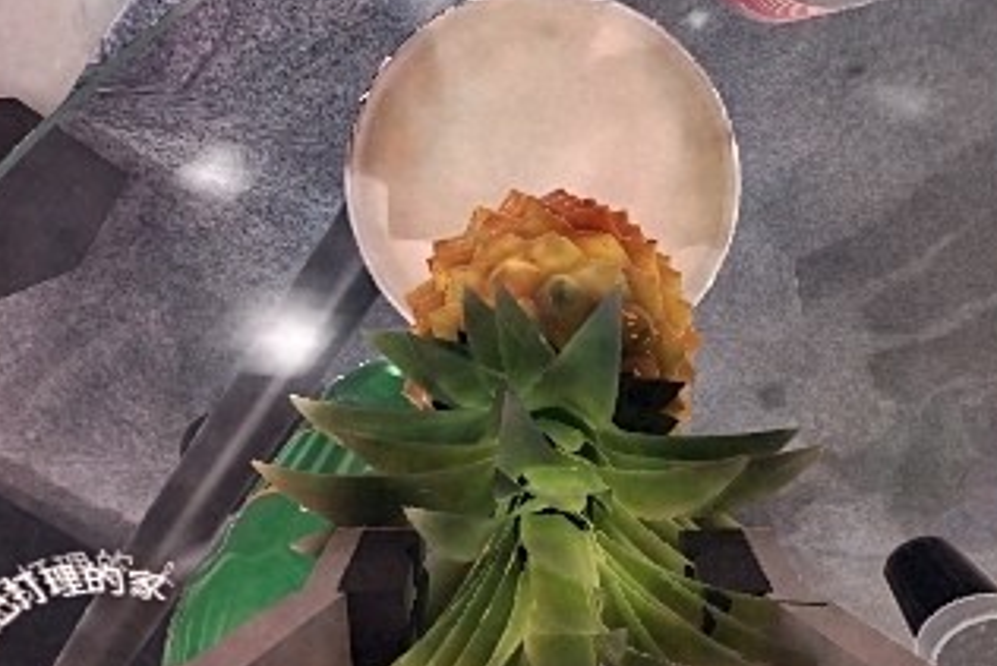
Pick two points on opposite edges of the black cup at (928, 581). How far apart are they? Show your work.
Real size ≈ 4.9 cm
Opposite edges: (893, 598), (971, 561)
Apparent size = √((971 - 893)² + (598 - 561)²) = 86 px
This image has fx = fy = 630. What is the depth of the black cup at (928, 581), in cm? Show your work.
Distance from the camera = focal length · real size / apparent size = 630 · 4.9 / 86 = 35.9 cm
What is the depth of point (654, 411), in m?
0.145
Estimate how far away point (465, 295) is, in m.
0.114
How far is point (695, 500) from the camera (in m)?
0.102
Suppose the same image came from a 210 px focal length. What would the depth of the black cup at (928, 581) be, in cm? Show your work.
Distance from the camera = focal length · real size / apparent size = 210 · 4.9 / 86 = 12.0 cm
